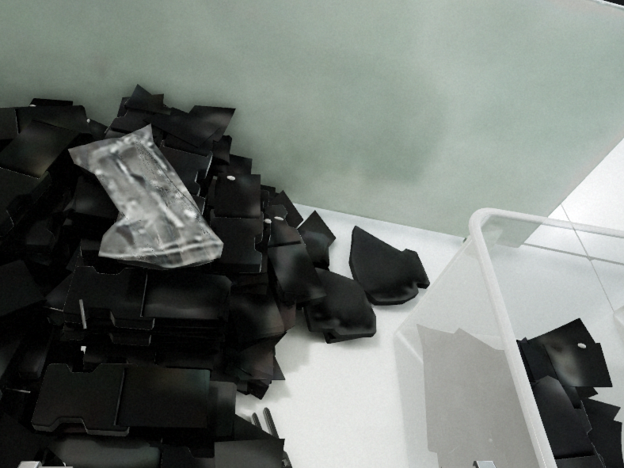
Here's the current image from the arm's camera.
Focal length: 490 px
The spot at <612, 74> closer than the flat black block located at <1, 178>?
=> no
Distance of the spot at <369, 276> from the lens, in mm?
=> 525 millimetres
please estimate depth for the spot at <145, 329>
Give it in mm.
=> 337 millimetres
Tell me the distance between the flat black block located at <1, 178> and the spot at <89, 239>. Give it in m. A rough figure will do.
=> 0.08 metres
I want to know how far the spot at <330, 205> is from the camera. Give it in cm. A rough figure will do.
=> 58 centimetres
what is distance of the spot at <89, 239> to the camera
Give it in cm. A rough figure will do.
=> 36 centimetres
